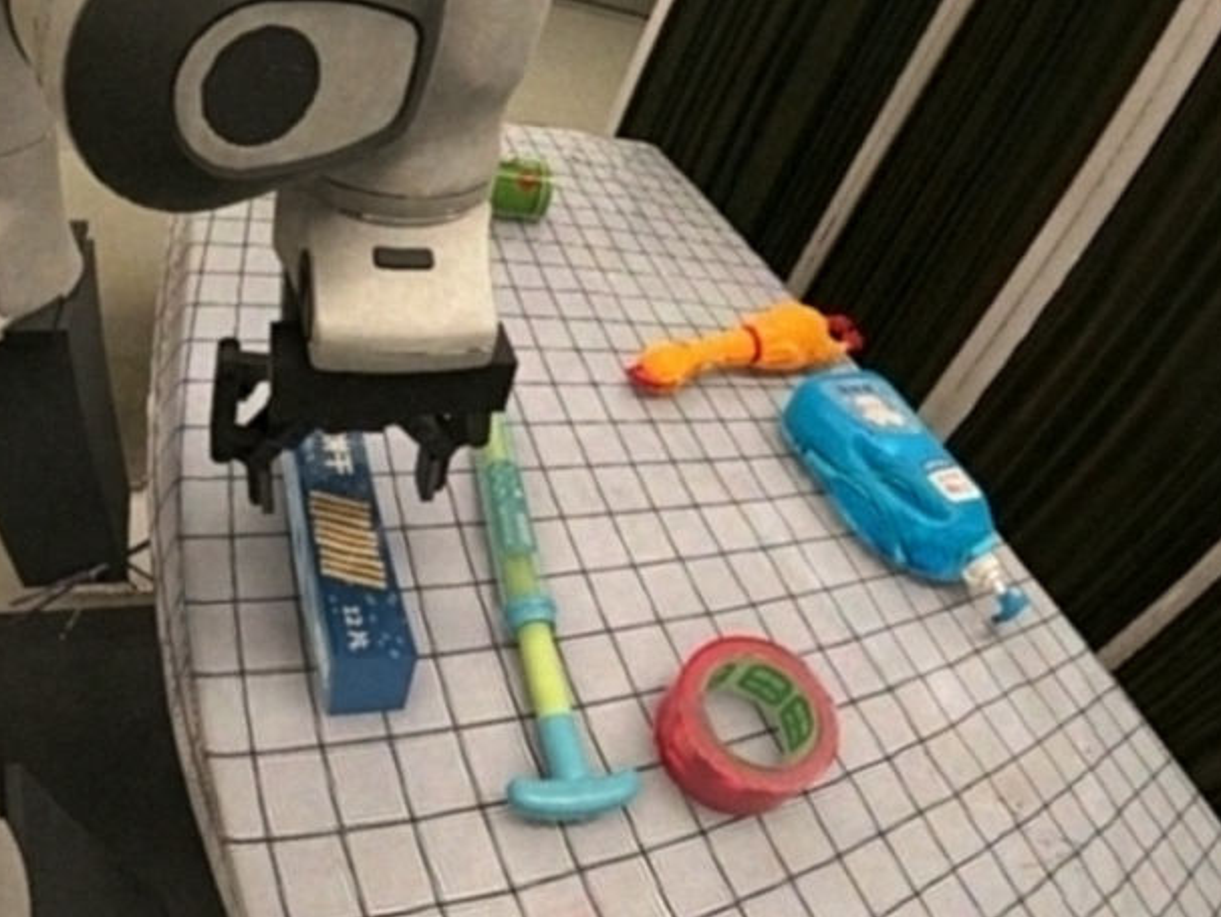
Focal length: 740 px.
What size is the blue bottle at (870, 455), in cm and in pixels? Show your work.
Physical size ≈ 22.7 cm
Endpoints: (804, 379), (967, 565)
Size in pixels = sqrt((967 - 804)^2 + (565 - 379)^2) = 247 px
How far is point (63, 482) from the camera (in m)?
0.511
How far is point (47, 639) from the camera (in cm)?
66.8
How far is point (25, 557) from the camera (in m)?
0.529
